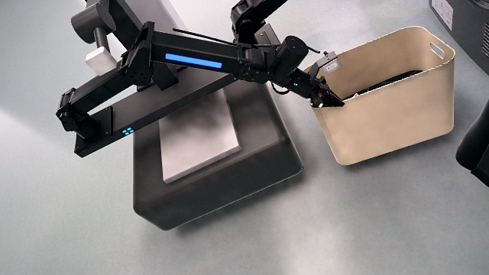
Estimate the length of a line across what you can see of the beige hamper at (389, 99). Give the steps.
True span ≈ 32.9 cm
Edges: (369, 41), (405, 146)
Span in pixels = √((405 − 369)² + (146 − 41)²) = 111 px
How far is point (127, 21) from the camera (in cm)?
81.0
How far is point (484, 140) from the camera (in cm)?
43.3
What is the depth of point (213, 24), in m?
1.878
